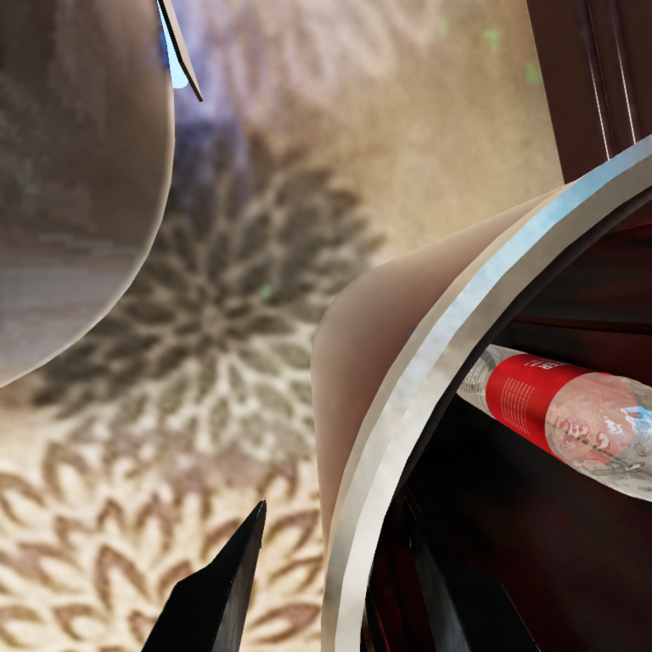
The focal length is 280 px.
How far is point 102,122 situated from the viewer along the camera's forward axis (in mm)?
120

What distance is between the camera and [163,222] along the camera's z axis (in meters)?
0.266

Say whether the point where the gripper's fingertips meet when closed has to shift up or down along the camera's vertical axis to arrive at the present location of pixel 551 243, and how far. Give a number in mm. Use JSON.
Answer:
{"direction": "up", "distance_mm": 76}

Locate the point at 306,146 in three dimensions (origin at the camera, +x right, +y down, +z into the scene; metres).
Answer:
(-0.019, -0.174, 0.269)

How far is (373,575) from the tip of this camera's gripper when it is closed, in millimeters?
56

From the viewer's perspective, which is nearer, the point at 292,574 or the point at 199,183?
the point at 199,183

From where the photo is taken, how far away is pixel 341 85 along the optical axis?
0.266m

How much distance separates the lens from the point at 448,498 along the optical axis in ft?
0.787

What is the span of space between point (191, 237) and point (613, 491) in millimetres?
385

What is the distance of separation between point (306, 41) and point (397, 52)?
0.088 meters

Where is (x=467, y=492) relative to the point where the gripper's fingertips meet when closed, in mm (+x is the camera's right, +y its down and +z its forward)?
(119, 82, 143)

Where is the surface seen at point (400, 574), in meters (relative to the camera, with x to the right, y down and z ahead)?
(0.039, 0.132, 0.147)

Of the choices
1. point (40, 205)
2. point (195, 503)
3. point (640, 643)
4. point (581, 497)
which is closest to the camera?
point (40, 205)

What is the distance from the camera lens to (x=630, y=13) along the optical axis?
0.212 metres

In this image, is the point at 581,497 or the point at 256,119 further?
the point at 256,119

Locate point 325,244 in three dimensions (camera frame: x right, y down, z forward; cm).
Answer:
(0.0, -8.3, 28.0)

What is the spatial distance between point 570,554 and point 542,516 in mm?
25

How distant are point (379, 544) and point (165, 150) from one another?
26.0 cm

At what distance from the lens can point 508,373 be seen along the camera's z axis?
207 millimetres

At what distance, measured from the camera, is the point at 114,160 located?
0.434 ft

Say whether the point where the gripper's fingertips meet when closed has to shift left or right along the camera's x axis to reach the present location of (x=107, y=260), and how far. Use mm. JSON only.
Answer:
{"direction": "left", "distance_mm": 126}

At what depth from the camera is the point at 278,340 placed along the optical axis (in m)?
0.286

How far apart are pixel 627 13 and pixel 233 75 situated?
1.057ft

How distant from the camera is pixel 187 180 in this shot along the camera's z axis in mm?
264

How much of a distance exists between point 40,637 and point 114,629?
76 mm

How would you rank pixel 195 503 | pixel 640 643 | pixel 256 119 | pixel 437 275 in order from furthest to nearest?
pixel 195 503 → pixel 256 119 → pixel 640 643 → pixel 437 275
